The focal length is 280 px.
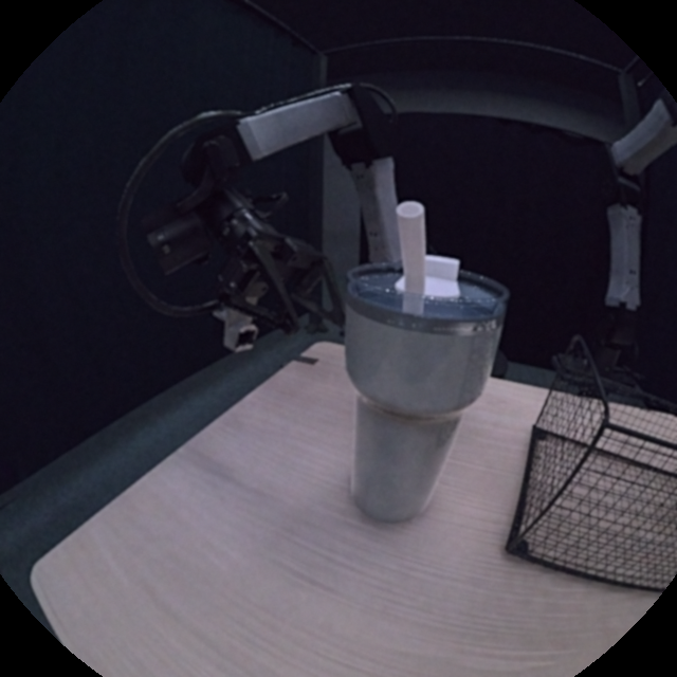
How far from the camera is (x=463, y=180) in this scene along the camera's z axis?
1.420 metres

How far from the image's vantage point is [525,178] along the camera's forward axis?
1.266 meters

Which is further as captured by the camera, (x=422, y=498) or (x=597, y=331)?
(x=597, y=331)

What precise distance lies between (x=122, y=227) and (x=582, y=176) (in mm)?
2102

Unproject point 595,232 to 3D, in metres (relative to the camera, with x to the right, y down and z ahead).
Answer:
(1.578, -0.654, 1.153)

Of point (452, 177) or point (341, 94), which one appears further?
point (452, 177)

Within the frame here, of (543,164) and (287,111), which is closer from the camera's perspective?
(287,111)

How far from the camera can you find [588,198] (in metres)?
1.101

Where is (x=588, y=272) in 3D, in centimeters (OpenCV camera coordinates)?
(157.0, -41.5, 126.1)

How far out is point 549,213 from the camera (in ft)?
4.168

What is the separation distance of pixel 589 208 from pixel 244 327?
1.989m

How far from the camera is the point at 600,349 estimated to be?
38.4 cm

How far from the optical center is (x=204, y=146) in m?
0.215

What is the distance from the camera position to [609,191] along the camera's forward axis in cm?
30.3

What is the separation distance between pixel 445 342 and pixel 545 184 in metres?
1.865

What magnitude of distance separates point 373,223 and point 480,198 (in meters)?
1.431

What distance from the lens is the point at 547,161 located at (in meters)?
1.145
